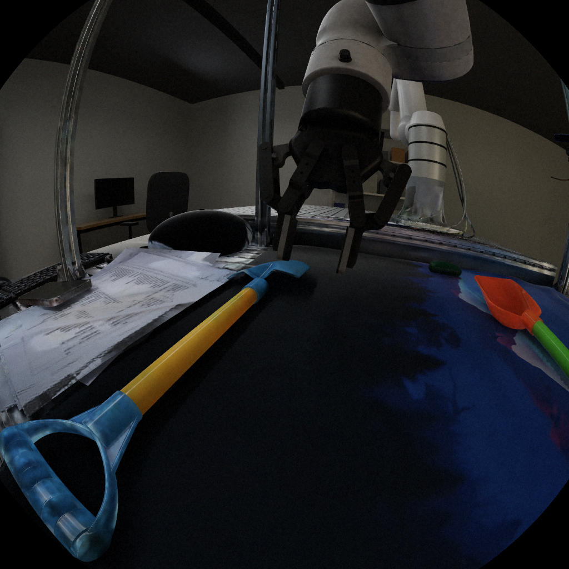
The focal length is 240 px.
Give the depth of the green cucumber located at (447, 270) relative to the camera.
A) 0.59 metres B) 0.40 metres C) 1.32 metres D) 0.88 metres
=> B
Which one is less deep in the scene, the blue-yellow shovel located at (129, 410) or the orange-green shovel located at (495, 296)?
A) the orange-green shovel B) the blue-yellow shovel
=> B
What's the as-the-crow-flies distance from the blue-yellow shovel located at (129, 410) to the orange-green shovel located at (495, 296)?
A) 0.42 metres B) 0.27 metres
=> A
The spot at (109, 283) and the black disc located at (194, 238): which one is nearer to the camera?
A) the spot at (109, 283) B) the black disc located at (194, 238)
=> A
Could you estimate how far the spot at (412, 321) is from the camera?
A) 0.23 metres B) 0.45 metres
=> A
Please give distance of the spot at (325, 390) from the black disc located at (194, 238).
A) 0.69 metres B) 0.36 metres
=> B
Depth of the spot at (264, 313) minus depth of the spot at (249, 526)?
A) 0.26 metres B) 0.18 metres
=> B
